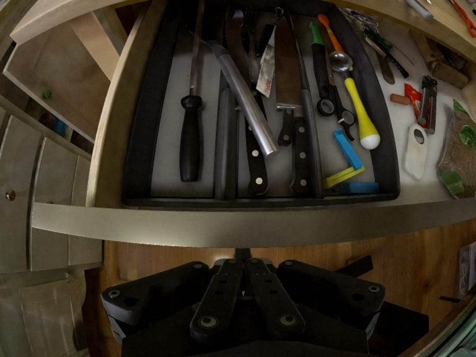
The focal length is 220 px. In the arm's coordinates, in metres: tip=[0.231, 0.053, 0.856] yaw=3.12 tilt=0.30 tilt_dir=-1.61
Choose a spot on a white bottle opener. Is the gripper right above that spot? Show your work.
White bottle opener: at (414, 157)
Spot straight below the gripper: (237, 235)
Error right in the image ≈ 0.287 m
Error up in the image ≈ 0.117 m
Image right, in the arm's axes = (cos(yaw), sin(yaw)) = (cos(3.12), sin(3.12)) = (-1.000, 0.022)
Image up, in the arm's axes = (-sin(yaw), cos(yaw)) = (-0.022, -1.000)
Move = error right × image right + error up × image up = 0.287 × (-1.000, 0.022) + 0.117 × (-0.022, -1.000) = (-0.290, -0.111) m
Target = tip + move = (0.231, 0.053) + (-0.290, -0.111) = (-0.059, -0.058) m
Distance to move = √((-0.290)² + (-0.111)²) = 0.311 m
Lined up (within 0.02 m)? 0.311 ≥ 0.02, so no
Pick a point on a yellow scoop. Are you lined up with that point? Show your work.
Yellow scoop: at (370, 140)
Spot straight below the gripper: (237, 235)
Error right in the image ≈ 0.172 m
Error up in the image ≈ 0.126 m
Image right, in the arm's axes = (cos(yaw), sin(yaw)) = (cos(3.12), sin(3.12)) = (-1.000, 0.022)
Image up, in the arm's axes = (-sin(yaw), cos(yaw)) = (-0.022, -1.000)
Move = error right × image right + error up × image up = 0.172 × (-1.000, 0.022) + 0.126 × (-0.022, -1.000) = (-0.175, -0.122) m
Target = tip + move = (0.231, 0.053) + (-0.175, -0.122) = (0.056, -0.069) m
Distance to move = √((-0.175)² + (-0.122)²) = 0.213 m
Lined up (within 0.02 m)? 0.213 ≥ 0.02, so no
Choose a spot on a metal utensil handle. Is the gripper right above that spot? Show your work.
Metal utensil handle: at (265, 141)
Spot straight below the gripper: (237, 235)
Error right in the image ≈ 0.027 m
Error up in the image ≈ 0.114 m
Image right, in the arm's axes = (cos(yaw), sin(yaw)) = (cos(3.12), sin(3.12)) = (-1.000, 0.022)
Image up, in the arm's axes = (-sin(yaw), cos(yaw)) = (-0.022, -1.000)
Move = error right × image right + error up × image up = 0.027 × (-1.000, 0.022) + 0.114 × (-0.022, -1.000) = (-0.030, -0.113) m
Target = tip + move = (0.231, 0.053) + (-0.030, -0.113) = (0.201, -0.060) m
Distance to move = √((-0.030)² + (-0.113)²) = 0.117 m
Lined up (within 0.02 m)? 0.117 ≥ 0.02, so no
